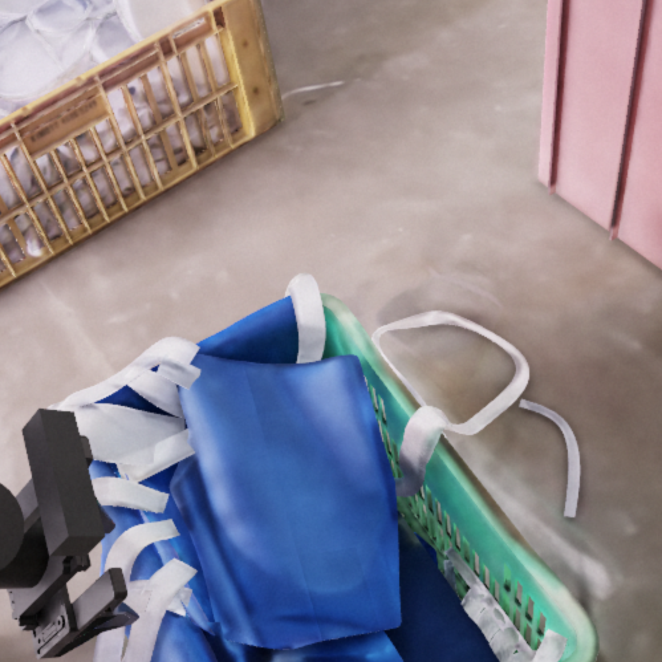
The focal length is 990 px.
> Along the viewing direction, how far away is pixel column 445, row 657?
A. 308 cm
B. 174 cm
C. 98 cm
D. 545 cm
C. 98 cm
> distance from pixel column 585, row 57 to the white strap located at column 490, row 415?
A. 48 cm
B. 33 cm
A. 48 cm
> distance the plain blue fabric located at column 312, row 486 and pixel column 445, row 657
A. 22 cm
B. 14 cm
A. 22 cm
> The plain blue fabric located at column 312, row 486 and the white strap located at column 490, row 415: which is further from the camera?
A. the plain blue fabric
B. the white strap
B. the white strap
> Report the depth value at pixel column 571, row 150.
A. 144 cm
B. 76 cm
A. 144 cm
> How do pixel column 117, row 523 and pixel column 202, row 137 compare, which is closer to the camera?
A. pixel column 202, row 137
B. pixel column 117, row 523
B. pixel column 117, row 523
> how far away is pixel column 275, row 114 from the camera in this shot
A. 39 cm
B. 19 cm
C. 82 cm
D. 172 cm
D. 172 cm
